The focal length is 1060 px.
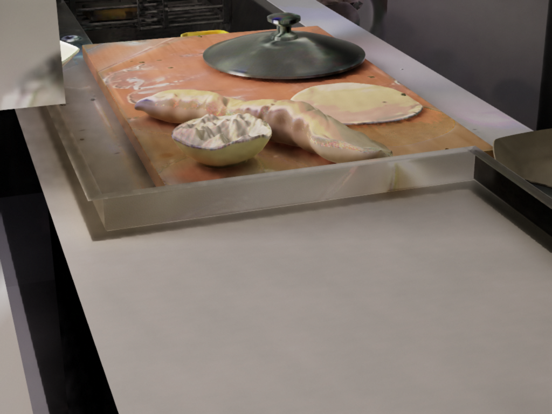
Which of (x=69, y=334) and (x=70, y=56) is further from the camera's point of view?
(x=69, y=334)

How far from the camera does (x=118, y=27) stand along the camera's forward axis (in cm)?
220.9

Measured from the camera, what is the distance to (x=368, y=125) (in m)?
1.34

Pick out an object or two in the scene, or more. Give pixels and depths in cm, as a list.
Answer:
- flour bowl [224, 153]: 117.3 cm
- whitish wrinkled food [204, 133]: 120.6 cm
- sink rack [151, 18]: 228.1 cm

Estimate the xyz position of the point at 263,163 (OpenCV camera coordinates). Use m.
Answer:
(-0.014, -0.051, 1.219)

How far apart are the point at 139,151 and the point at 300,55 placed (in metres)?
0.36

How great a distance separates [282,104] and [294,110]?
0.073 ft

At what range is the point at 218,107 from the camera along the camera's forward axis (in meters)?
1.30

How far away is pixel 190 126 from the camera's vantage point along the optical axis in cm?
123.0

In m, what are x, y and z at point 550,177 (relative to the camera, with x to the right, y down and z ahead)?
(0.317, -0.034, 1.222)

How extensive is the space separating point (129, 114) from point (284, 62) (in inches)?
10.35

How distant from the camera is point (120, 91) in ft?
4.85

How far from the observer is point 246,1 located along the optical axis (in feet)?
7.03

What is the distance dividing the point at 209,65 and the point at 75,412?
2.206ft

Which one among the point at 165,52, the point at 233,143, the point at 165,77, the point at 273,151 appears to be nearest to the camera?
the point at 233,143

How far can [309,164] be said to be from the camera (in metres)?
1.22

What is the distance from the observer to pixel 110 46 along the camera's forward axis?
66.88 inches

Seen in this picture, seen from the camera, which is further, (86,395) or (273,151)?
(86,395)
